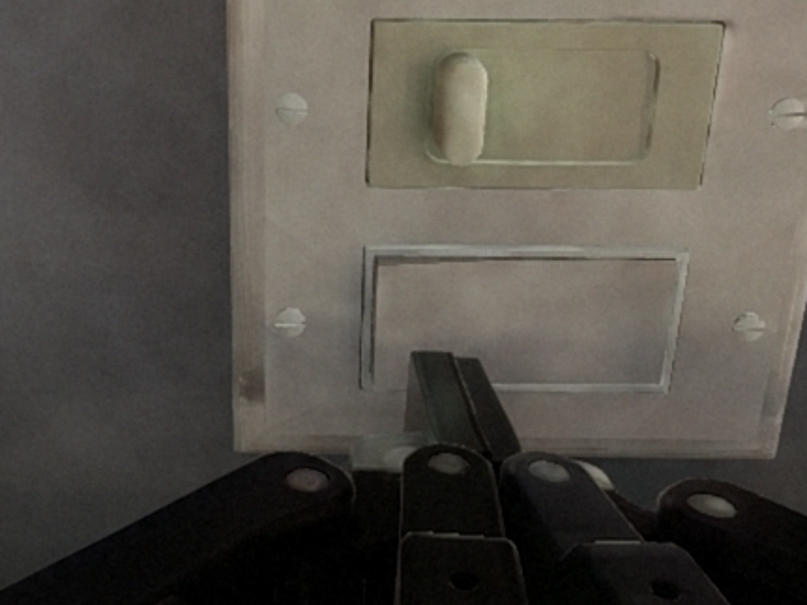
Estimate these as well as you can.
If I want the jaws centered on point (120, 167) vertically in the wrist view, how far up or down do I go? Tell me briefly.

Approximately 1.3 inches up.

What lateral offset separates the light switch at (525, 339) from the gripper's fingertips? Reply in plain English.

0.9 inches right to line up with the light switch at (525, 339).

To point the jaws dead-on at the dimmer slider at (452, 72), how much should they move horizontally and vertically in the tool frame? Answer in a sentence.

Translate 0.2 inches right and 2.2 inches up.

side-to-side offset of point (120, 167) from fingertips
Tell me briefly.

Close to 2.4 inches left.

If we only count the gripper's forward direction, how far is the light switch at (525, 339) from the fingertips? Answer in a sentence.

That'd be 1.5 inches.

